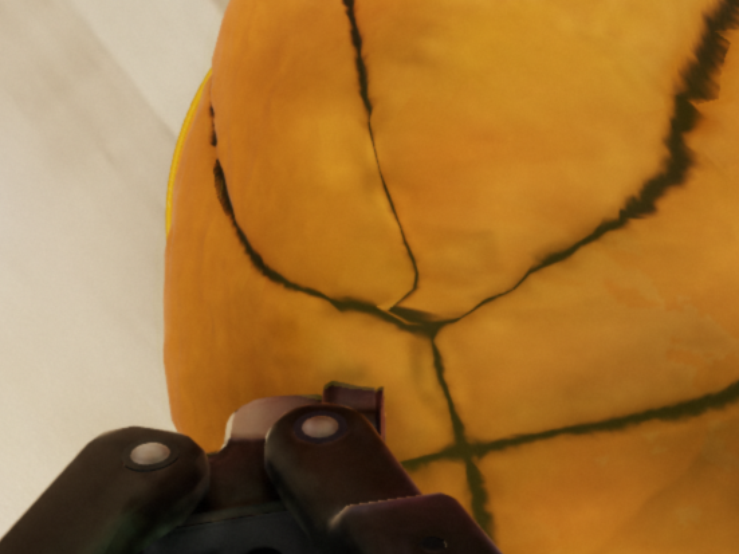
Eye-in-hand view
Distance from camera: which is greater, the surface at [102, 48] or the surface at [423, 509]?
the surface at [102, 48]
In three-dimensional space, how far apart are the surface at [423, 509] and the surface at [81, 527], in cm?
3.3 cm
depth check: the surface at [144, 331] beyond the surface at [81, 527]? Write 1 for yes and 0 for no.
1
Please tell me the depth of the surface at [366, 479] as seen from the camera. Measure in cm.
10.9 cm
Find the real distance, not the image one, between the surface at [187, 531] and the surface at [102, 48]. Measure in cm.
16.3 cm
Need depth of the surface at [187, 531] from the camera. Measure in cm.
11.1 cm
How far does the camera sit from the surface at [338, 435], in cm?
11.7 cm
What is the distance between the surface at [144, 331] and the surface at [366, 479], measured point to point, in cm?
17.5 cm
